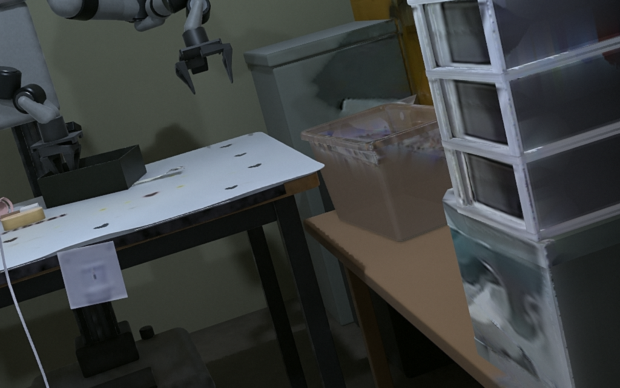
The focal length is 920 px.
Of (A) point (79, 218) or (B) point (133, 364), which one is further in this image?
(B) point (133, 364)

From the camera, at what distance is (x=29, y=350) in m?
3.104

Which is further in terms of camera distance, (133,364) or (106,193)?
(133,364)

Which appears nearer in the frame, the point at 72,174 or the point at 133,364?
the point at 72,174

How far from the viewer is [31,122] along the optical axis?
7.736ft

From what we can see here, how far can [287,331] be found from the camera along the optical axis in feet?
7.656

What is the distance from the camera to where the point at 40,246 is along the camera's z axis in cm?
165.5

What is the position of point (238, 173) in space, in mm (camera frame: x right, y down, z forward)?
(-143, -42, 1842)

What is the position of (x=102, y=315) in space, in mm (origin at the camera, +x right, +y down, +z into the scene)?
(-566, 331, 2499)

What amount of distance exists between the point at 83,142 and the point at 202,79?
1.473 feet

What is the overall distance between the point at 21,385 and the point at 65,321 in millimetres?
264

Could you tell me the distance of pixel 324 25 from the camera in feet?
10.370

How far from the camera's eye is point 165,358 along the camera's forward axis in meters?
2.489

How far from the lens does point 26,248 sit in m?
1.671

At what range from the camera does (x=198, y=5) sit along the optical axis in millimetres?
2144

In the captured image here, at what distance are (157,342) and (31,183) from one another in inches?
23.05

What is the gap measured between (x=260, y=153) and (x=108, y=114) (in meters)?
1.198
